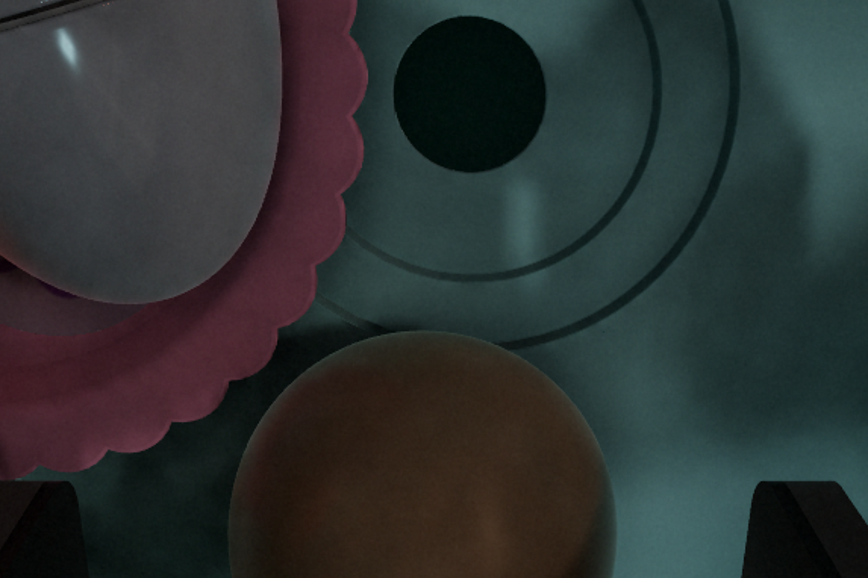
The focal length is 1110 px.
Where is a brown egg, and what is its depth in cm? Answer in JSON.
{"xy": [474, 550], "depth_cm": 10.0}
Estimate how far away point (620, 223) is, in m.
0.132
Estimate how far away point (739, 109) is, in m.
0.126
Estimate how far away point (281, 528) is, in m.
0.106
